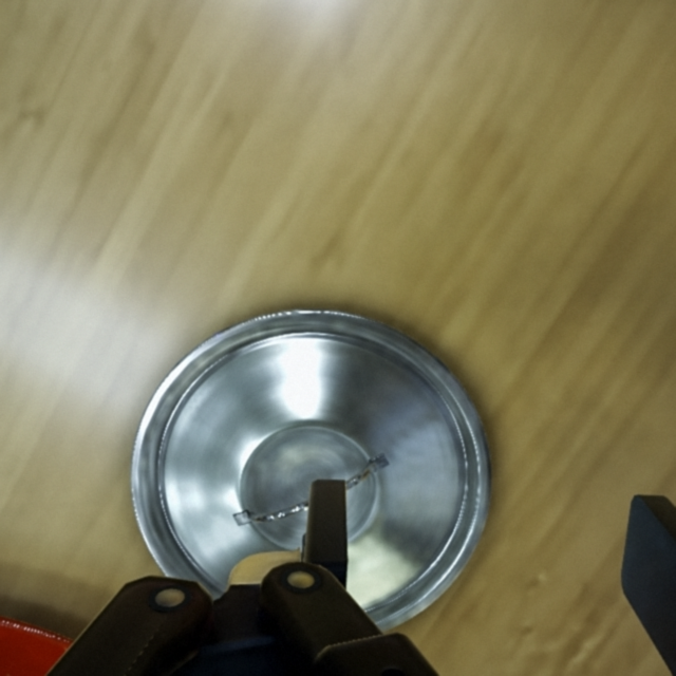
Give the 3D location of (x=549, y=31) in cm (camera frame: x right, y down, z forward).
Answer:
(6.4, -9.2, 24.4)

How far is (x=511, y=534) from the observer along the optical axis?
0.283 meters

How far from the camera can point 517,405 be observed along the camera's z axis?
0.272 metres

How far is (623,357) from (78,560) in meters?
0.201

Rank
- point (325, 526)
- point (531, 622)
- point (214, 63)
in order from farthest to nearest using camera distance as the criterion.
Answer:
point (531, 622) > point (214, 63) > point (325, 526)

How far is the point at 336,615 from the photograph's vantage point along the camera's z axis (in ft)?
0.364

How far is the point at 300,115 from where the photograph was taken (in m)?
0.251

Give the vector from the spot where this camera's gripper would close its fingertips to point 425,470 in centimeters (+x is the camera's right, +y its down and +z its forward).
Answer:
(-0.1, 0.7, 10.2)

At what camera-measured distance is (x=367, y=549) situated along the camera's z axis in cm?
27.6

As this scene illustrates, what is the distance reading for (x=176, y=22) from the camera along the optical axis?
0.246 m

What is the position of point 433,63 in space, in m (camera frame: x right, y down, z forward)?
(0.029, -0.083, 0.247)

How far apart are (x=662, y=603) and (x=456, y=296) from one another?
0.441ft

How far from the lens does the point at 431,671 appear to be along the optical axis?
0.094m

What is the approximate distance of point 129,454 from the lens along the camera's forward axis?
0.279 m

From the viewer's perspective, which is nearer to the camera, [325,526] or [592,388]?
[325,526]

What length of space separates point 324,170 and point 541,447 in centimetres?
11.8

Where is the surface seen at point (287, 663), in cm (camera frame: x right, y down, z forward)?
(-0.7, 4.7, 11.6)

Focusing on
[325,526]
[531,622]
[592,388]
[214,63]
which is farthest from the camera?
[531,622]

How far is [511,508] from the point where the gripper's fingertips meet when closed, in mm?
116

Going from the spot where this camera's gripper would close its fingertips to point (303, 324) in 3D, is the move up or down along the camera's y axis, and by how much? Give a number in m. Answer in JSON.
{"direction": "up", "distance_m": 0.042}

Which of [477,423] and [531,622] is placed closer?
[477,423]

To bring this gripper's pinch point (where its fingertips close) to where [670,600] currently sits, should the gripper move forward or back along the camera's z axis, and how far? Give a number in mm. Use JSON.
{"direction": "back", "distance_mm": 28}

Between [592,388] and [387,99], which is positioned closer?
[387,99]

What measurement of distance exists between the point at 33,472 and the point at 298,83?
159mm

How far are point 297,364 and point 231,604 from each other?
0.478 ft

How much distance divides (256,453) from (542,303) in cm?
10.5

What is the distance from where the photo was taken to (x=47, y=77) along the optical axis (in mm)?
250
